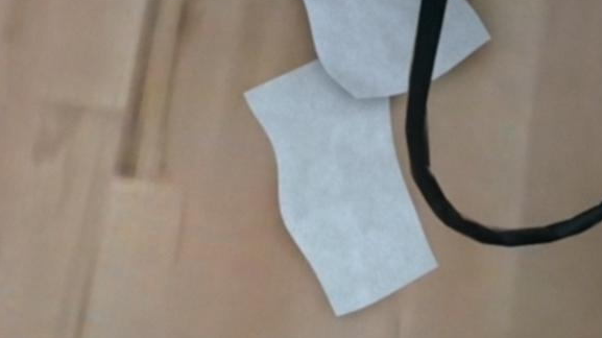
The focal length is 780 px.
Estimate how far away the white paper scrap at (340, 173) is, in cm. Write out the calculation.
Real size ≈ 10.7 cm
Endpoints: (306, 64), (380, 299)
Size in pixels = √((380 − 306)² + (299 − 64)²) = 246 px
Depth = focal length × real size ÷ size in pixels = 780 × 10.7 ÷ 246 = 33.9 cm
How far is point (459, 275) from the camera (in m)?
0.328
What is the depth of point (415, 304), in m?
0.328
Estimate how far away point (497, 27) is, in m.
0.344
